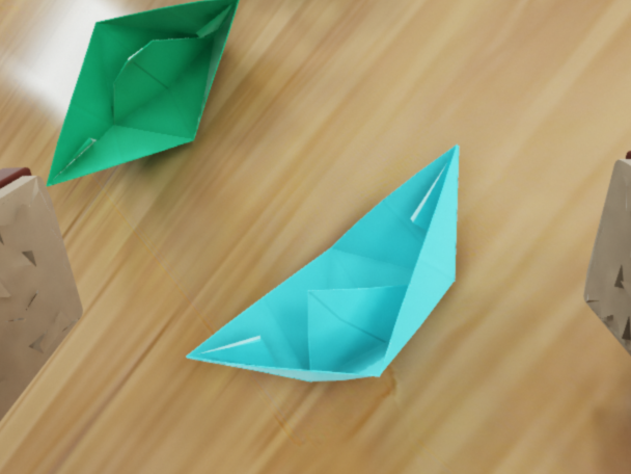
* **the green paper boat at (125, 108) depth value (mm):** 385
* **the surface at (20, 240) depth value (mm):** 62
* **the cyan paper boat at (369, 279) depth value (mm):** 296
